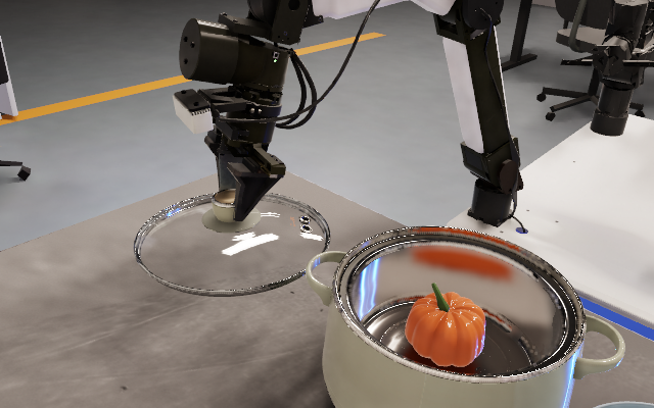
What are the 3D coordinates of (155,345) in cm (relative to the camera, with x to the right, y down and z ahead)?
(-19.7, 16.3, 68.1)

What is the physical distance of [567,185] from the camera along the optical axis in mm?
1061

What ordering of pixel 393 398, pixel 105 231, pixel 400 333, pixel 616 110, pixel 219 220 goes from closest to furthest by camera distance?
pixel 393 398
pixel 400 333
pixel 219 220
pixel 105 231
pixel 616 110

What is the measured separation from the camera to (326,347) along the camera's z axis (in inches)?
23.06

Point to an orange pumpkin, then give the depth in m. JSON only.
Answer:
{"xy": [447, 329], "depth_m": 0.568}

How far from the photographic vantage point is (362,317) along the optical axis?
2.133ft

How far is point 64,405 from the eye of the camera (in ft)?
1.968

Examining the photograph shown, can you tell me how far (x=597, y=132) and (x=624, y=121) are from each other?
0.056 meters

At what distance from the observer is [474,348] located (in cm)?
57.4

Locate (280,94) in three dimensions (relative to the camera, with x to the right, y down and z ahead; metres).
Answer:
(-0.053, -0.124, 0.669)

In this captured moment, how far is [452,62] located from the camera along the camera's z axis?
78.9 centimetres

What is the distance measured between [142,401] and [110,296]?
191 mm

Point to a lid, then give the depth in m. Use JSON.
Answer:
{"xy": [208, 253], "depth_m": 0.662}

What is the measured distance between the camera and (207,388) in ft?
2.058

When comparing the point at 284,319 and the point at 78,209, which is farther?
the point at 78,209

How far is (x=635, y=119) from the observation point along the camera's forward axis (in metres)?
1.336

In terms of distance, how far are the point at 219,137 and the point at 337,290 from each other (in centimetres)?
25.3

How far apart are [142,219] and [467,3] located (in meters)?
0.571

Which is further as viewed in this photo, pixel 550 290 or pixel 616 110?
pixel 616 110
